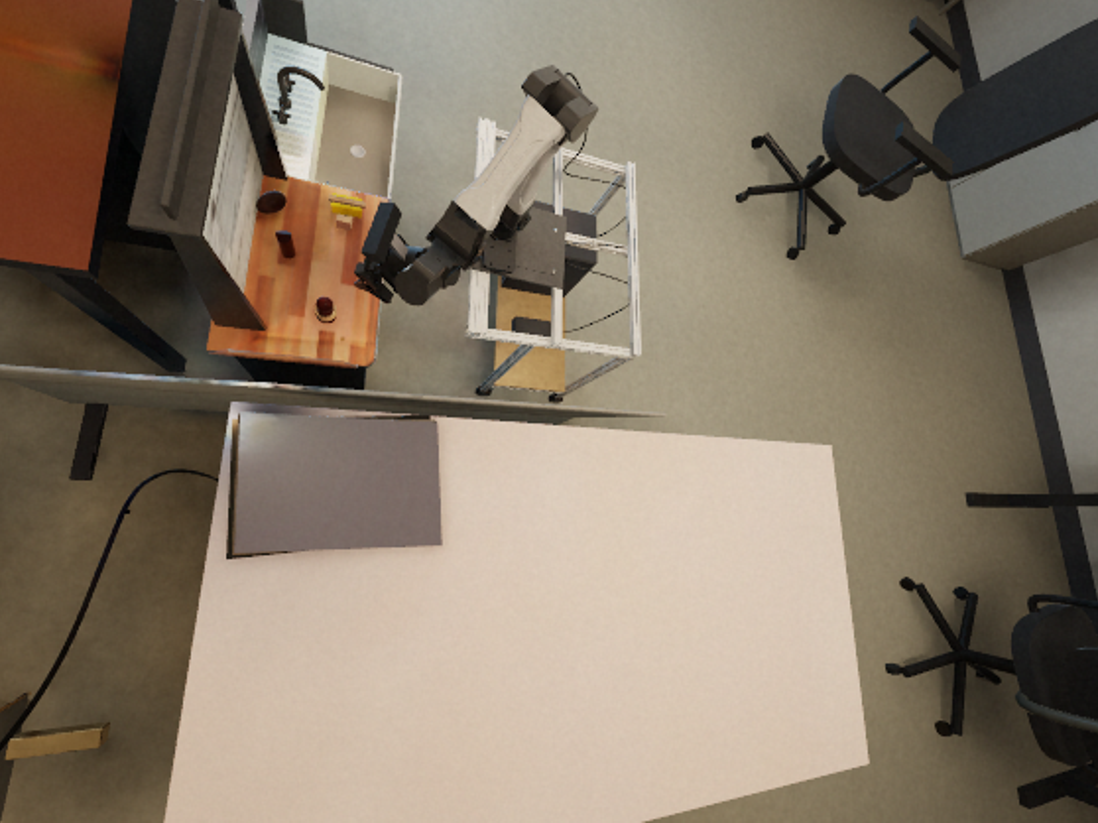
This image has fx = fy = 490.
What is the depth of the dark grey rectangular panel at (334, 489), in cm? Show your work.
Actual span ≈ 20.9 cm
Edges: (334, 417), (334, 549)
Apparent span = 549 − 417 = 132 px
Distance = focal length × actual span / apparent span = 490 × 20.9 / 132 = 77.6 cm
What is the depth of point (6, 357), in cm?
121.1
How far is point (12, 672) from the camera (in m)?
1.103
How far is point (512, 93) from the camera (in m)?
1.945
